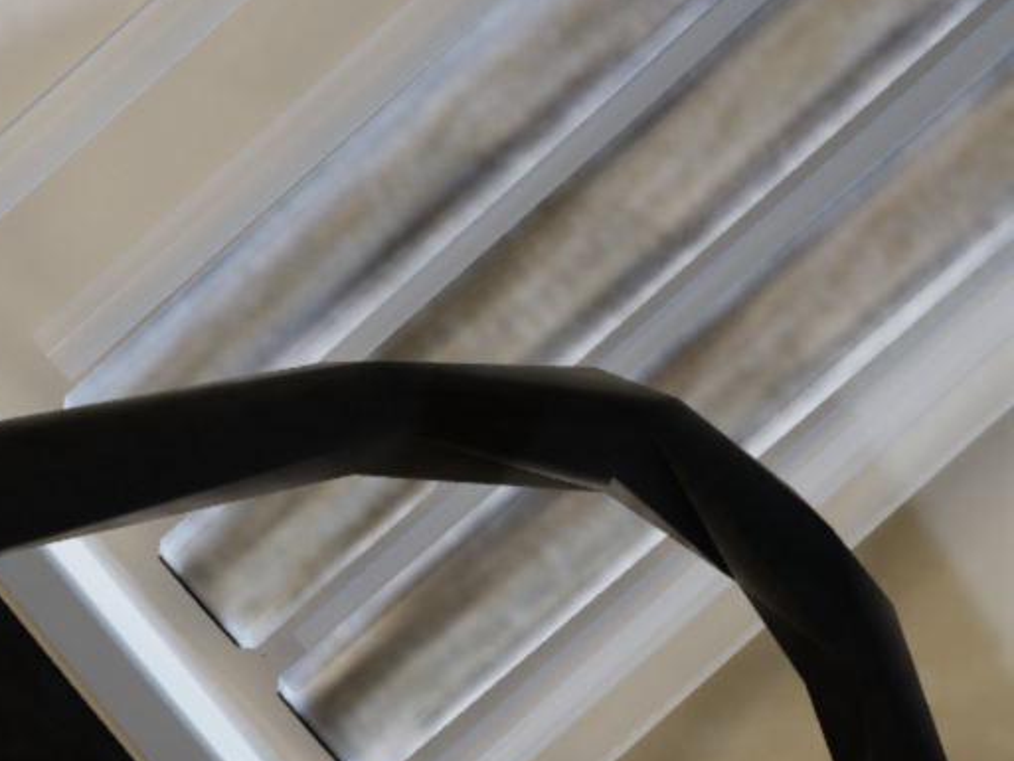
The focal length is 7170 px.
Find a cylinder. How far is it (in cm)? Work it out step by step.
Position in the image: (799, 64)
Edges: (688, 71), (782, 177)
Span in the image = √((782 − 688)² + (177 − 71)²) = 142 px
Actual span ≈ 1.0 cm
Depth = focal length × actual span / span in the image = 7170 × 1.0 / 142 = 50.5 cm
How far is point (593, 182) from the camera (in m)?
0.516
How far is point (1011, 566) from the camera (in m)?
0.531
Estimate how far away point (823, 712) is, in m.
0.337
